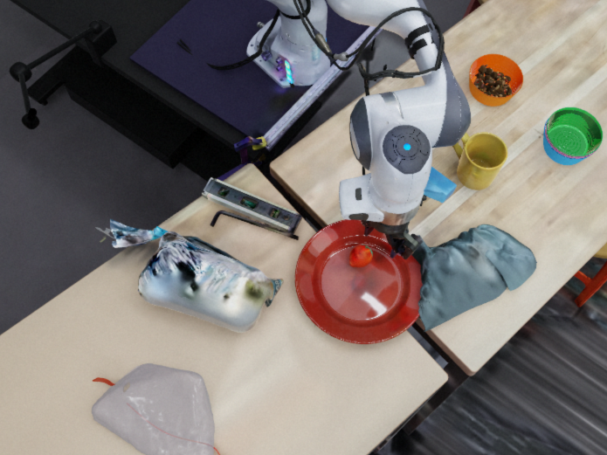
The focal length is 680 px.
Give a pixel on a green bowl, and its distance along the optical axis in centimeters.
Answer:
[575, 122], 145.1 centimeters

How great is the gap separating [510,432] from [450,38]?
4.148ft

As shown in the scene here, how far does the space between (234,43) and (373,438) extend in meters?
1.103

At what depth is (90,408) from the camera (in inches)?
48.31

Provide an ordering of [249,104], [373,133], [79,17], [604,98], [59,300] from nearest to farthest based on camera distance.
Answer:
[373,133]
[59,300]
[604,98]
[249,104]
[79,17]

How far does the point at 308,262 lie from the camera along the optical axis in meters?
1.323

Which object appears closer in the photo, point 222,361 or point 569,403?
point 222,361

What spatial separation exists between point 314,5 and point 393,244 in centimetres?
67.4

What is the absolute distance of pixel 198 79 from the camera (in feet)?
5.797

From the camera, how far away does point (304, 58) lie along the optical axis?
1.683 m

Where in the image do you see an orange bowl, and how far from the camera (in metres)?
(512, 70), 1.507 metres

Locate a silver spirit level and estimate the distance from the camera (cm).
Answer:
[219, 188], 139.4 cm

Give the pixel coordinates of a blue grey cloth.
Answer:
[495, 258]

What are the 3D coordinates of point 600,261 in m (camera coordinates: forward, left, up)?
(2.377, -1.062, -0.122)

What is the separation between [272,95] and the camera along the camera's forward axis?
175.1cm

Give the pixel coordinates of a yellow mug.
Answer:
(472, 168)

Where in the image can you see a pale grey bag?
(163, 396)

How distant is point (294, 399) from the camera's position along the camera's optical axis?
123.5 centimetres

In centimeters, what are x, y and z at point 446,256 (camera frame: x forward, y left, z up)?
(129.1, -27.5, -5.5)

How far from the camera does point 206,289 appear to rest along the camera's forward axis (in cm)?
121.1

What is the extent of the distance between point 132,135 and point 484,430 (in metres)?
1.529

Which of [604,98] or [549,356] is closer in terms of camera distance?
[604,98]

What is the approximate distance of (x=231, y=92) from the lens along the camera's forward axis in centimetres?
175.3
